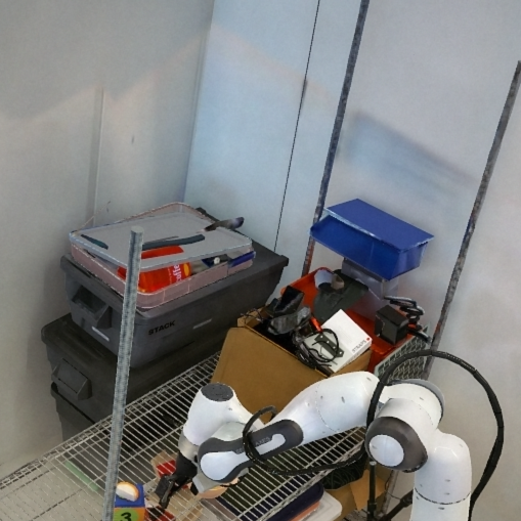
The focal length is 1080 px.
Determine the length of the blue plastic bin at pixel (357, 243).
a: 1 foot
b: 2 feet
a

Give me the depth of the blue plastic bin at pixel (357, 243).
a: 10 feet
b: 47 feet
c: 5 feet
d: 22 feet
a

